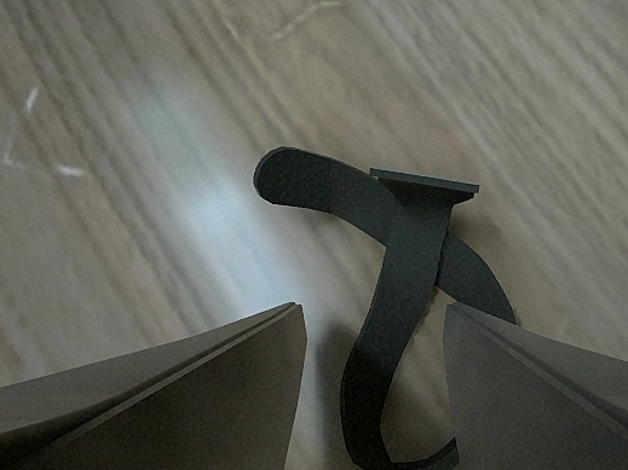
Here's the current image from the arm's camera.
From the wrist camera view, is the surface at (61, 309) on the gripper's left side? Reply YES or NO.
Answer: YES
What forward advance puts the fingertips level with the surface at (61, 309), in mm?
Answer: 11
